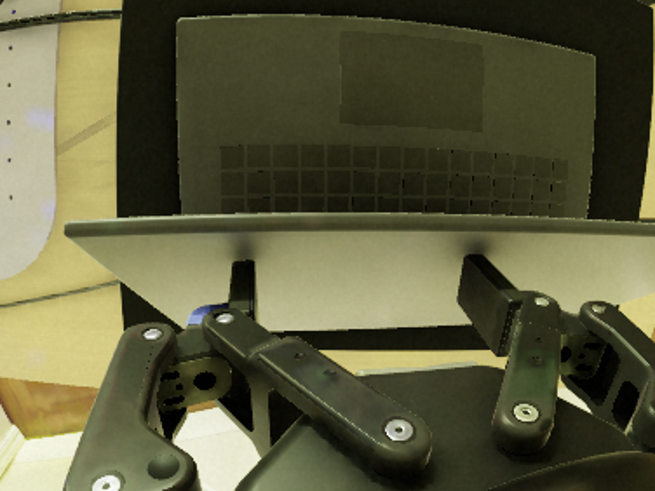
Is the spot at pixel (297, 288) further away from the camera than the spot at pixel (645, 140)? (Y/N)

N

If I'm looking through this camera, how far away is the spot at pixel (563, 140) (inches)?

13.5

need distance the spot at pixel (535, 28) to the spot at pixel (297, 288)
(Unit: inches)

12.1

